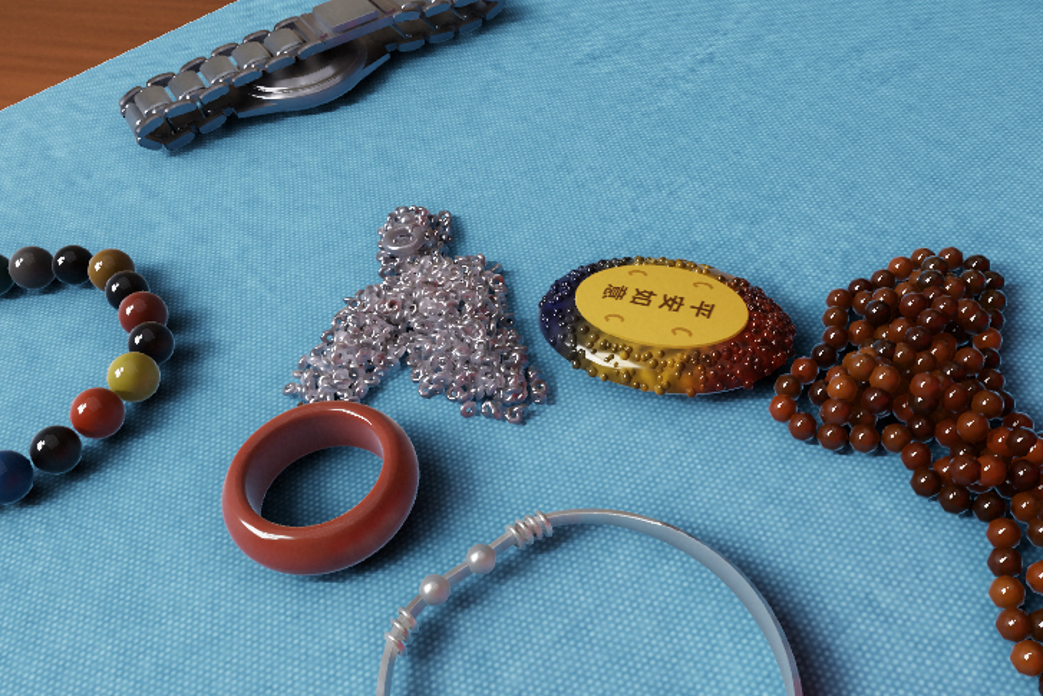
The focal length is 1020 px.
### Please tell me whether the silver bangle or the tangled necklace @ (472, 342) is farther from the camera.
the tangled necklace

### How broad is the red brown ring? No need to be exact.
3 cm

### Work out whether the silver wristwatch or the red brown ring is the more distant one.
the silver wristwatch

